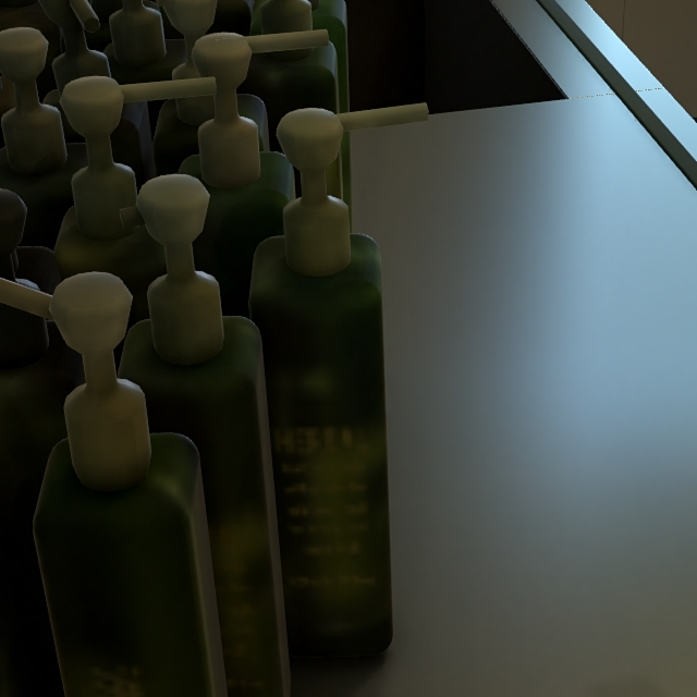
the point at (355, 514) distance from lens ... 62.6 centimeters
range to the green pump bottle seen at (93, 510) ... 47.2 centimeters
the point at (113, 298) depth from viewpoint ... 44.8 centimeters
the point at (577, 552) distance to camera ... 72.6 centimeters
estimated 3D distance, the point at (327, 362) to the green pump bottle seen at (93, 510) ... 13.8 centimeters
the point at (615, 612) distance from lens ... 69.3 centimeters
